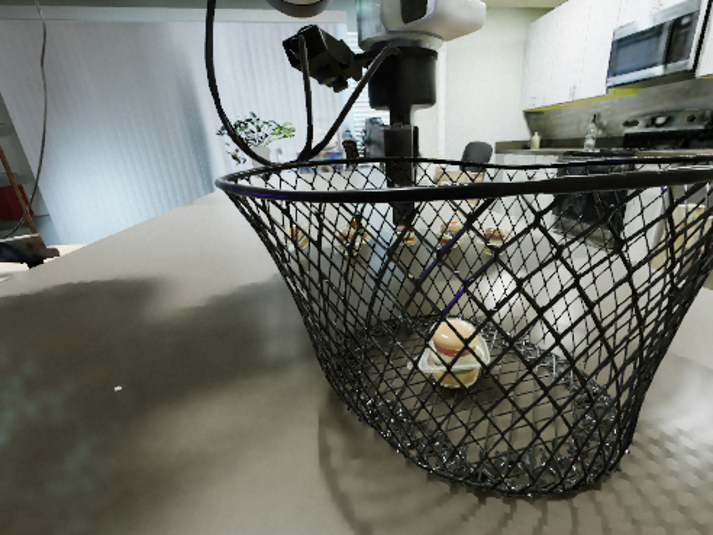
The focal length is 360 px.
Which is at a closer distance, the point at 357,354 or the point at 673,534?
the point at 673,534

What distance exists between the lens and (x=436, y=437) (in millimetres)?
142

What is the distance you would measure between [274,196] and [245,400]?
0.129m

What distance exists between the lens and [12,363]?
0.246m

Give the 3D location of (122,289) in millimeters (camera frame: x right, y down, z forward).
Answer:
(-215, 25, 367)

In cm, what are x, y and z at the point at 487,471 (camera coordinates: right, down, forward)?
(5.1, 7.8, 12.3)

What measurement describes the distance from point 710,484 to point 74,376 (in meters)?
0.309

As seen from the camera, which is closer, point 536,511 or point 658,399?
point 536,511

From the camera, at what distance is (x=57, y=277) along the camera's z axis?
42.0 centimetres

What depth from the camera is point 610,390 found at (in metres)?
0.158

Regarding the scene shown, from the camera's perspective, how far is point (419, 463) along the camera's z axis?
0.130m

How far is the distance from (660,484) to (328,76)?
0.396 metres

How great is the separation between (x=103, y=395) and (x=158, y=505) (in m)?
0.095

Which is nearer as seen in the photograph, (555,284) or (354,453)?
(354,453)

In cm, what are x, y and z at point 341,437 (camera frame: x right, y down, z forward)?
(-0.4, 7.5, 15.2)

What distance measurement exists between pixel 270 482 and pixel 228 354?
0.356 feet

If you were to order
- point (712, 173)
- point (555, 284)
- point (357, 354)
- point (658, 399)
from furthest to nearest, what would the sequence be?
point (555, 284), point (357, 354), point (658, 399), point (712, 173)

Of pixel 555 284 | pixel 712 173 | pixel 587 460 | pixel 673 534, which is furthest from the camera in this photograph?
pixel 555 284

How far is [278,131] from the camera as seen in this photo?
1727 millimetres

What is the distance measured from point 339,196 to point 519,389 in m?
0.146

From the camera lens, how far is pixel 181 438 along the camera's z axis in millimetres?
163

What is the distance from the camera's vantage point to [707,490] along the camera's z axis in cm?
10.5

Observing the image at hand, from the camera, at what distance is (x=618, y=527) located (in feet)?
0.325
